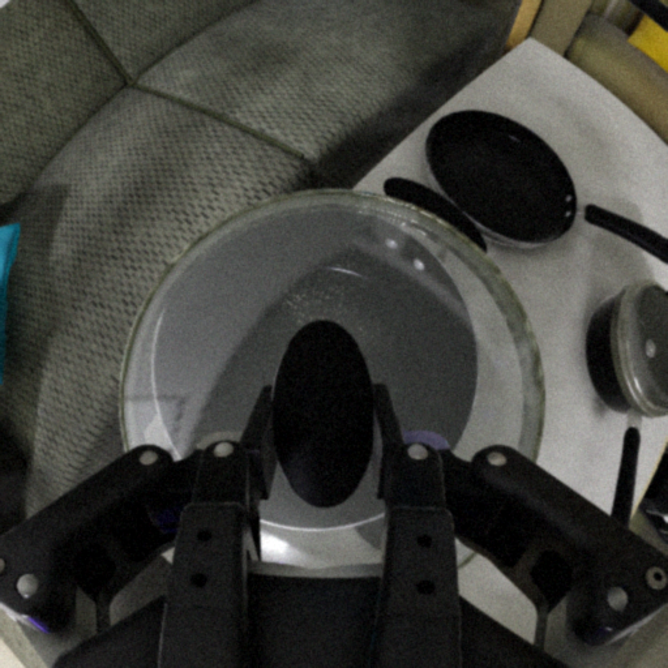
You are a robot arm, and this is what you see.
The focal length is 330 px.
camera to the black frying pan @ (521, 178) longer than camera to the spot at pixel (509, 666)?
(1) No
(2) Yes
(2)
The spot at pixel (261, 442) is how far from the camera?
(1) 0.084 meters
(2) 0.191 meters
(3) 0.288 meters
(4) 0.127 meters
(1)
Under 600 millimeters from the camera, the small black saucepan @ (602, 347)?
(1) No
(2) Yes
(2)
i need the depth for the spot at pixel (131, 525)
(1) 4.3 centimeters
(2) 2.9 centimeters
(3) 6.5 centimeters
(3)
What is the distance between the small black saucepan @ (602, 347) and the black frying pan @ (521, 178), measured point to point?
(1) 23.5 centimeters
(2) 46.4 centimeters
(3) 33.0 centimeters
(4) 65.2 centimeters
(1)
